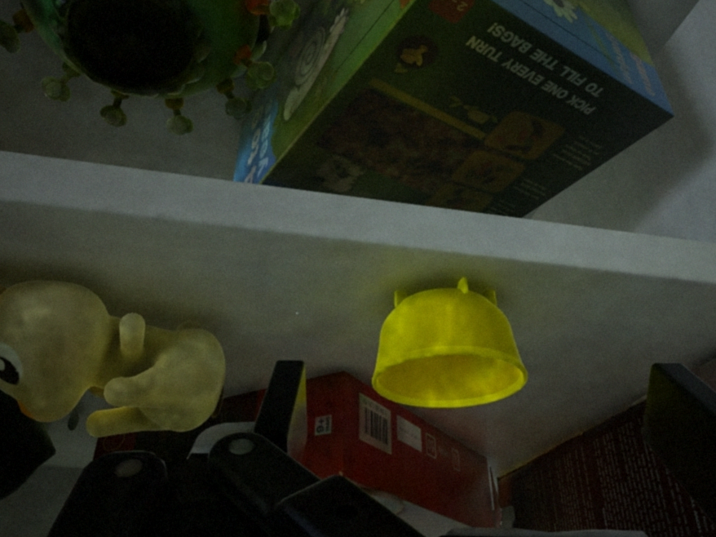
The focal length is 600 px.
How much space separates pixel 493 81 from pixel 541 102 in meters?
0.037

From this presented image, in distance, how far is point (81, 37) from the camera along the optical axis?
408 millimetres

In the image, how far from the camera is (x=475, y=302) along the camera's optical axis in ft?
0.746

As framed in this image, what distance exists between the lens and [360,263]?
0.229 metres

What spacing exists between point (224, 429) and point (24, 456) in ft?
0.831

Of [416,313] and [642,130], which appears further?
[642,130]

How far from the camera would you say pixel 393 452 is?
342 millimetres

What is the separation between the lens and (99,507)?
0.093 meters

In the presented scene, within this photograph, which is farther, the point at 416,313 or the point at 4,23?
the point at 4,23

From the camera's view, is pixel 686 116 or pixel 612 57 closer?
pixel 612 57

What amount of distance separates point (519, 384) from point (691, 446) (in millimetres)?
107

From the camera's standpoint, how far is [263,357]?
12.12 inches

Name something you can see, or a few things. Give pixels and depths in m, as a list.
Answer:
- cream toy rabbit (156, 389): 0.228 m
- yellow bowl (430, 345): 0.215 m
- small green toy (116, 113): 0.473 m

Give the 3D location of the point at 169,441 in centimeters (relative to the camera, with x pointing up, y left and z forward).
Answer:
(-10.5, 11.5, 36.7)

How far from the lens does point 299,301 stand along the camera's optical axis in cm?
25.6

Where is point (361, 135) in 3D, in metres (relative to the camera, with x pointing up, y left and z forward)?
(0.088, -0.002, 0.396)

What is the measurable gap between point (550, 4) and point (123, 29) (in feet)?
0.913

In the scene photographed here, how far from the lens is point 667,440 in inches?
5.63
